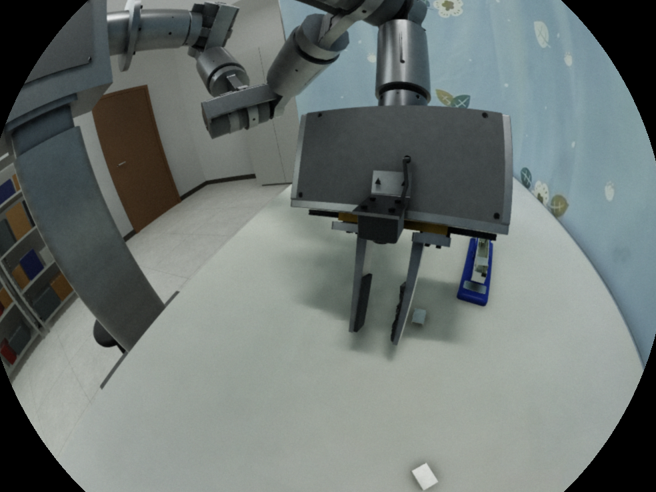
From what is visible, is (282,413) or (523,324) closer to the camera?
(282,413)

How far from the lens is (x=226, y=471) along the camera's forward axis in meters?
0.107

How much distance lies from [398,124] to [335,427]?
224 millimetres

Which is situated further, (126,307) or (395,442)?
(126,307)

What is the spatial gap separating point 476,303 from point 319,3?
344 mm

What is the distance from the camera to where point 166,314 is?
25.8 cm

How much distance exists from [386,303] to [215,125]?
1.257 ft

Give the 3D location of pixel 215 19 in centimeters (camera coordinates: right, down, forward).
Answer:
(-28.5, -57.9, 35.1)

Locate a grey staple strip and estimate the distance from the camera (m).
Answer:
(425, 479), 0.090 m

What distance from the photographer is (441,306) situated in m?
0.220

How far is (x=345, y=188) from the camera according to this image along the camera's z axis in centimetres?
16.7

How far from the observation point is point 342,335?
213mm

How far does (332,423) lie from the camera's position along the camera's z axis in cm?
14.3

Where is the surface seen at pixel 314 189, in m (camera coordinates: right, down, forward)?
(-0.011, -0.044, 0.179)

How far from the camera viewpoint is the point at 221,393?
0.168 m

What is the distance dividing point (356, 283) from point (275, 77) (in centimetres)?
30.8

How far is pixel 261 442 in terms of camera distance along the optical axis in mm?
131

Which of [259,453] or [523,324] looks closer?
[259,453]
